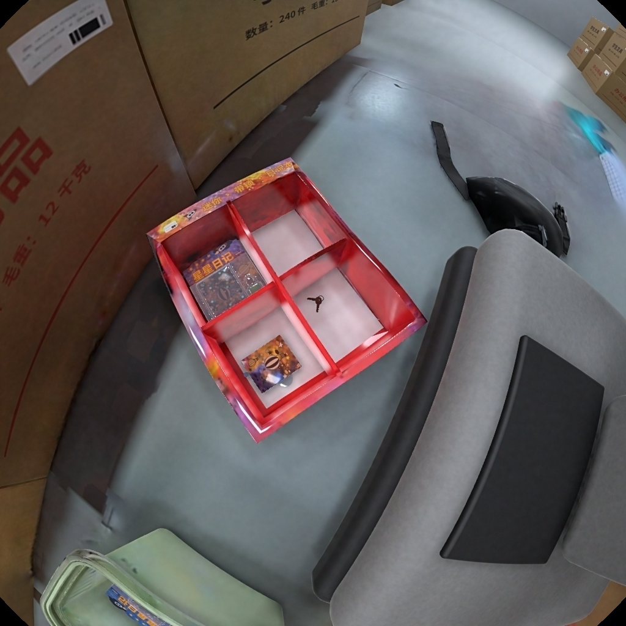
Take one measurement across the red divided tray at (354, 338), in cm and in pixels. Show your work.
Actual span ≈ 23.2 cm
Opposite edges: (193, 344), (353, 232)
Span in pixels = √((353 − 193)² + (344 − 232)²) = 195 px
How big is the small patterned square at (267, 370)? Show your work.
Actual span ≈ 6.5 cm
Opposite edges: (253, 380), (293, 354)
Span in pixels = √((293 − 253)² + (380 − 354)²) = 48 px
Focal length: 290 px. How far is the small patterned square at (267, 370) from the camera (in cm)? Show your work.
Depth = focal length × actual span / span in pixels = 290 × 6.5 / 48 = 39.3 cm
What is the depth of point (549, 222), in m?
0.421
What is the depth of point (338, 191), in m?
0.478
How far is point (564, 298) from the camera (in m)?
0.224
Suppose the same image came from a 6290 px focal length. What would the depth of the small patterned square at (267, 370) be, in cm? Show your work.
Depth = focal length × actual span / span in pixels = 6290 × 6.5 / 48 = 851.8 cm
